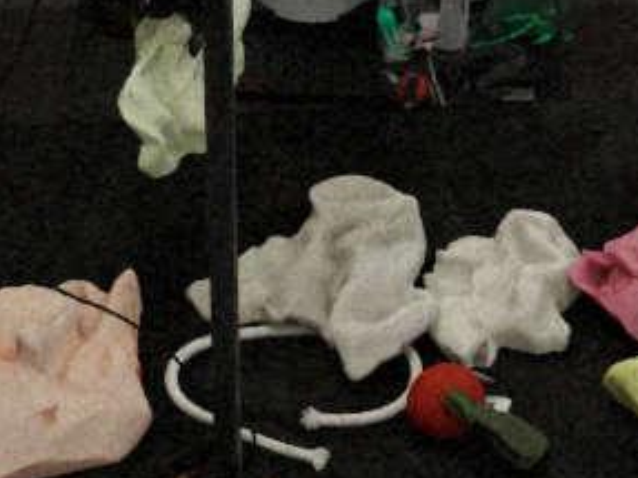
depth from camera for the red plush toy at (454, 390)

9.7 feet

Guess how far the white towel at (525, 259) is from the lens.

10.2 feet

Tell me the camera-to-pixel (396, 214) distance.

10.3 feet

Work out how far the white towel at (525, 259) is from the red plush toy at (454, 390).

0.7 feet

